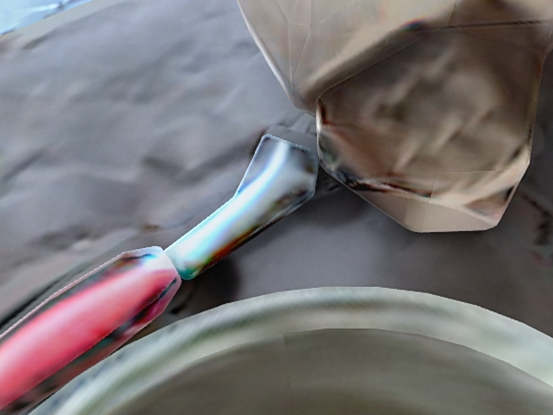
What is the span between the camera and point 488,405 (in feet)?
0.312

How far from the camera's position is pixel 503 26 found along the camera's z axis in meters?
0.226

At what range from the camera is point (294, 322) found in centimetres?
8.7

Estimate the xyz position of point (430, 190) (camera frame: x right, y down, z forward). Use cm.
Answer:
(5.3, -0.6, 21.5)

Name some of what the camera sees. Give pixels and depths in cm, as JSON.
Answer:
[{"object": "red handled scraper", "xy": [59, 324], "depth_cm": 20.7}]

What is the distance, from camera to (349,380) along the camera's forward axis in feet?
0.348

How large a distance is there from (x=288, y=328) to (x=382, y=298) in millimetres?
14

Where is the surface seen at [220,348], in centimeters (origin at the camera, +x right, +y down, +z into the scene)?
(-0.8, 1.9, 8.6)

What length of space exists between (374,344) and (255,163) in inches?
6.83

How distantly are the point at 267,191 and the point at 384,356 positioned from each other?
16.1cm

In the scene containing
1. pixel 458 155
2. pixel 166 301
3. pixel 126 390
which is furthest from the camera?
pixel 166 301

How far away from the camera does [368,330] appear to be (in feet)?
0.284

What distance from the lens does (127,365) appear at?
8.6 cm

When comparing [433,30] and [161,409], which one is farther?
[433,30]

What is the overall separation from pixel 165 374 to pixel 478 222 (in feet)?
0.579

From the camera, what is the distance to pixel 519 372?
8.2cm

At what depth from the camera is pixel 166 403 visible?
9.2cm

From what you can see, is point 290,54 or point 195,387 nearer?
point 195,387
